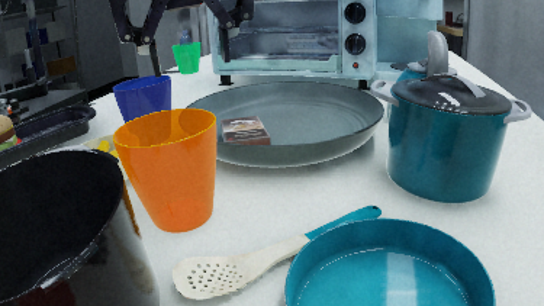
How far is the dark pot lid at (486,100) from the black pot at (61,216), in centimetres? Approx. 32.7 cm.
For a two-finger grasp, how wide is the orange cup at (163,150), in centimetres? Approx. 6.5 cm.
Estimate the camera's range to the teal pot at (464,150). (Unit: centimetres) Approx. 21.9 cm.
